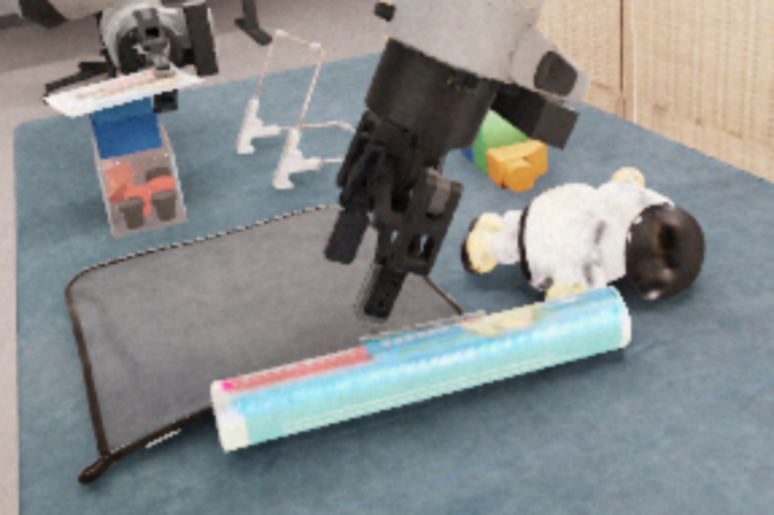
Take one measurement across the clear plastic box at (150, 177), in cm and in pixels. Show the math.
True size ≈ 7.4 cm
Endpoints: (102, 189), (177, 172)
Size in pixels = √((177 - 102)² + (189 - 172)²) = 77 px
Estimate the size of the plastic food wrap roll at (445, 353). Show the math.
True size ≈ 29.0 cm
Endpoints: (215, 414), (625, 307)
Size in pixels = √((625 - 215)² + (414 - 307)²) = 424 px
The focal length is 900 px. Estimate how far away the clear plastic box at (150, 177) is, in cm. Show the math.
Depth = focal length · true size / size in pixels = 900 · 7.4 / 77 = 86.5 cm
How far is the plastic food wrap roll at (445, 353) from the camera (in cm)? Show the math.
Depth = focal length · true size / size in pixels = 900 · 29.0 / 424 = 61.6 cm
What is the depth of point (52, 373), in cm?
69.8
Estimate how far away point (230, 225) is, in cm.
92.5
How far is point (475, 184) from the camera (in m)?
0.97
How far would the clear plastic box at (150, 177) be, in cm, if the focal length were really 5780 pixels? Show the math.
Depth = focal length · true size / size in pixels = 5780 · 7.4 / 77 = 555.5 cm
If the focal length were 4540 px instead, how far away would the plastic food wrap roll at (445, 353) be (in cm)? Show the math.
Depth = focal length · true size / size in pixels = 4540 · 29.0 / 424 = 310.5 cm
